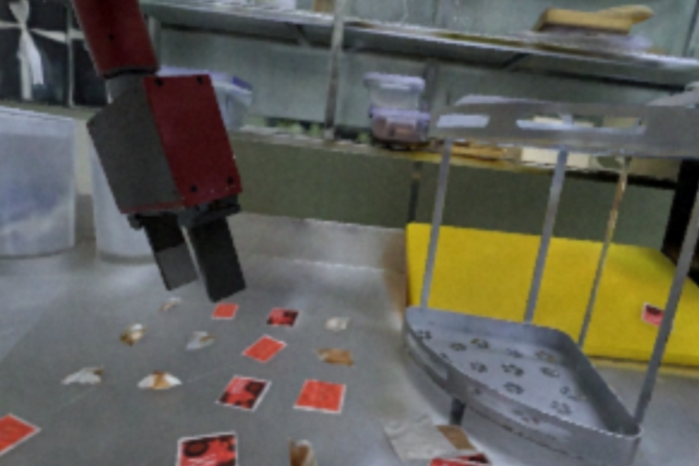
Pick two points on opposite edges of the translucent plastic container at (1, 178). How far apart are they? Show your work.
Actual span ≈ 25.3 cm
Opposite edges: (10, 120), (10, 258)
Span in pixels = 258 - 120 = 138 px
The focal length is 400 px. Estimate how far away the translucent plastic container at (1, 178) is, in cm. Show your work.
Distance from the camera = focal length × actual span / span in pixels = 400 × 25.3 / 138 = 73.3 cm
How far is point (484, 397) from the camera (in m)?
0.434
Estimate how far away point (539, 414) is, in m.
0.371
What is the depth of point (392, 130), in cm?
98.3
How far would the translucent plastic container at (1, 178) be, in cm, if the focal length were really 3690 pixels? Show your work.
Distance from the camera = focal length × actual span / span in pixels = 3690 × 25.3 / 138 = 676.5 cm
